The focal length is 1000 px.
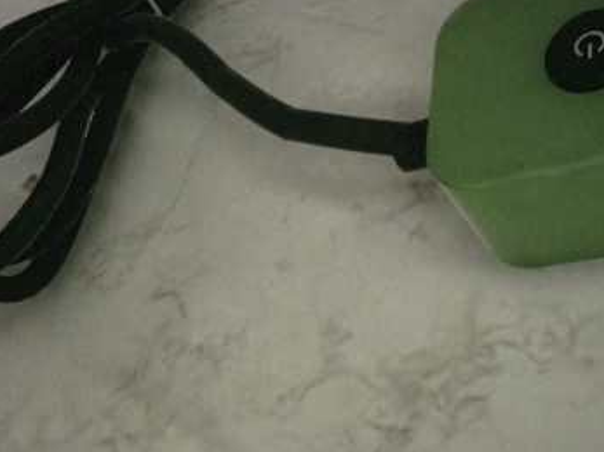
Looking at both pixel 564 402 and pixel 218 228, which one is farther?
pixel 218 228

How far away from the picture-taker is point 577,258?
0.18 metres

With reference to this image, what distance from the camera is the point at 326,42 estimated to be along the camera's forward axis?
10.14 inches

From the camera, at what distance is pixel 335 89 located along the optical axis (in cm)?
24.6

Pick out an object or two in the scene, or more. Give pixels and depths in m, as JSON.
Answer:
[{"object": "black cord", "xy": [195, 58], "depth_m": 0.235}]

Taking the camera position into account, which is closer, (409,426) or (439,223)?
(409,426)

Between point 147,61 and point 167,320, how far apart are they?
95 millimetres

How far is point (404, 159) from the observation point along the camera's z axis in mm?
195

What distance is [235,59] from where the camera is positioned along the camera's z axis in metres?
0.28

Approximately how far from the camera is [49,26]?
0.867ft

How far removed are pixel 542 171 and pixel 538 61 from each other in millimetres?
23

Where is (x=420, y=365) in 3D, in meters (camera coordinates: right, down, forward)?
(0.023, 0.027, 0.192)

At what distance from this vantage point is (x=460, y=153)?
6.82 inches

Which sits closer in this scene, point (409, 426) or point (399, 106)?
point (409, 426)

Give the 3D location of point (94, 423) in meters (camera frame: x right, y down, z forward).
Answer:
(-0.048, 0.045, 0.232)

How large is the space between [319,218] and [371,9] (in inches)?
2.43

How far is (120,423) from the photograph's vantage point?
0.745ft
